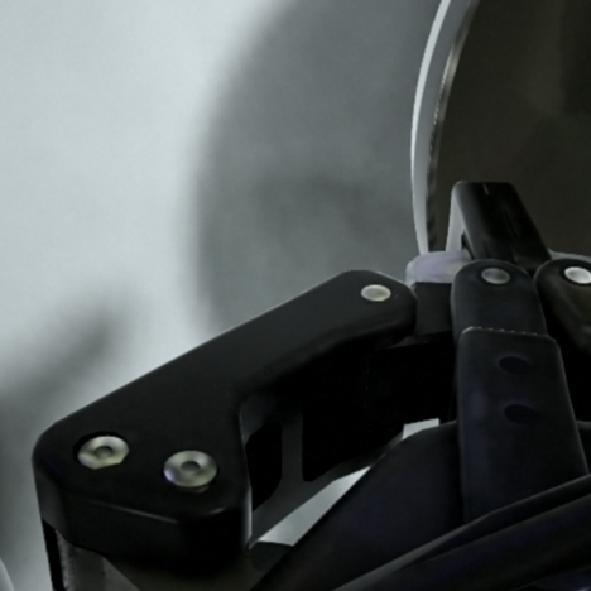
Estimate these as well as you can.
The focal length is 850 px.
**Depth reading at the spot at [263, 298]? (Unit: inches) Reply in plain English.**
Measured from the camera, the spot at [263, 298] is 11.4 inches away.

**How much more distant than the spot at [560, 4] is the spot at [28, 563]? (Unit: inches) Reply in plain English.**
Measured from the camera, the spot at [28, 563] sits behind the spot at [560, 4] by 2.2 inches.

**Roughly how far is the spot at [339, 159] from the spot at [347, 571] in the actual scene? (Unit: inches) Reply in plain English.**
The 3D distance between the spot at [339, 159] and the spot at [347, 571] comes to 8.3 inches.

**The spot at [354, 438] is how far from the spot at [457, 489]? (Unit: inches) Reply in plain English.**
The straight-line distance between the spot at [457, 489] and the spot at [354, 438] is 1.5 inches.

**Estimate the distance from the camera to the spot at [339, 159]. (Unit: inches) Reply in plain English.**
The spot at [339, 159] sits 11.0 inches from the camera.

